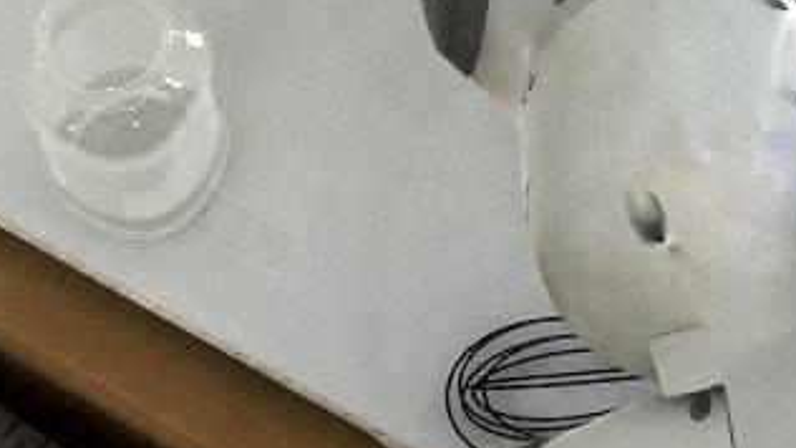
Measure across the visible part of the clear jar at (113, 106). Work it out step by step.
Actual size ~ 8.1 cm
Edge pixels: (33, 125), (210, 85)
Size in pixels = sqrt((210 - 33)**2 + (125 - 85)**2) = 181 px
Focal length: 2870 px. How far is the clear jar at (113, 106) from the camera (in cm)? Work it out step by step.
Depth = focal length * actual size / size in pixels = 2870 * 8.1 / 181 = 128.4 cm
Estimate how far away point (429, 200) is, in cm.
138.4
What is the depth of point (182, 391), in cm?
140.9
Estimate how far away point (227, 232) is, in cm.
139.0
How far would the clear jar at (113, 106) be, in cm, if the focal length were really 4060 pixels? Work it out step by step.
Depth = focal length * actual size / size in pixels = 4060 * 8.1 / 181 = 181.7 cm
